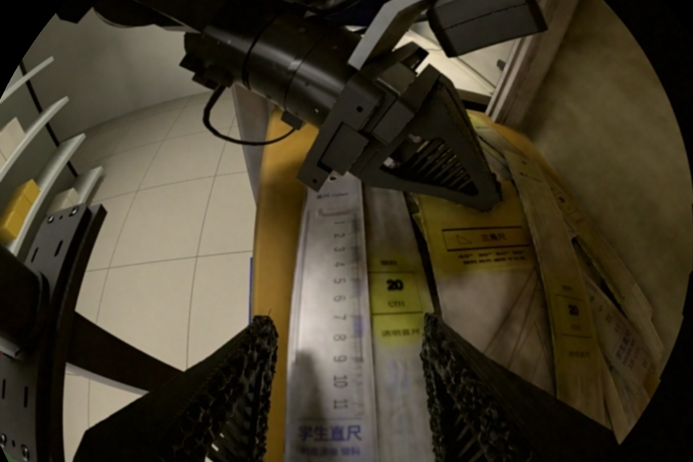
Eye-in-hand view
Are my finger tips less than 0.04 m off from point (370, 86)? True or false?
False.
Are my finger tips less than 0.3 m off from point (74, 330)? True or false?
True.
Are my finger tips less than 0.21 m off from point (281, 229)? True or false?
True.
